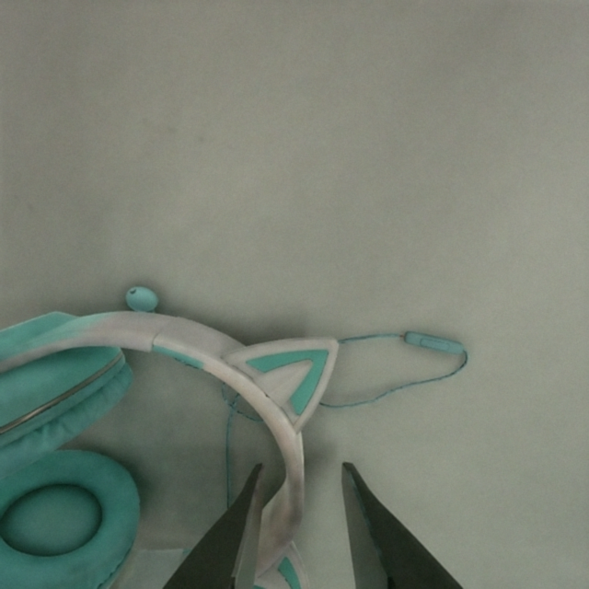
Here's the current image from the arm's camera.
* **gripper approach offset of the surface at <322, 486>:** 2.3 cm
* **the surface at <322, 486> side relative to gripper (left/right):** right
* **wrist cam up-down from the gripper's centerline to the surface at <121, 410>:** up: 3.0 cm
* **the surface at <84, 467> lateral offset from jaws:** left: 13.8 cm
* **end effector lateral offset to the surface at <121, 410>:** left: 11.8 cm
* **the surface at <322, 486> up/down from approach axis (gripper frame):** down: 1.4 cm
